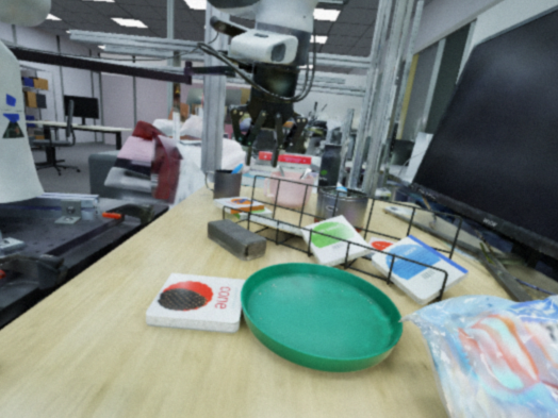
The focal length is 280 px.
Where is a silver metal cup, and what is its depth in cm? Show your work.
Position in the image: (225, 186)
Opposite edges: (205, 185), (241, 182)
Size in the image = sqrt((241 - 205)^2 + (185 - 182)^2) = 36 px
True size: about 10.8 cm
Depth = focal length * true size / size in the image = 280 * 10.8 / 36 = 84.0 cm
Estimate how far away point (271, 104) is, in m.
0.47
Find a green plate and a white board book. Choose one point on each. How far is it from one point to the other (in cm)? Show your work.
Green plate: pixel (310, 306), depth: about 34.8 cm
White board book: pixel (253, 218), depth: about 55.1 cm
Difference in the image plane: about 12.6 cm
Depth difference = 55.1 - 34.8 = 20.3 cm
Straight-line distance = sqrt(difference in the image plane^2 + depth difference^2) = sqrt(12.6^2 + 20.3^2) = 23.9 cm
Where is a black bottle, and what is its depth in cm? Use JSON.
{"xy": [327, 162], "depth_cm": 112.4}
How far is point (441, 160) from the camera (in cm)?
77.4
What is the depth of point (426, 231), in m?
0.69
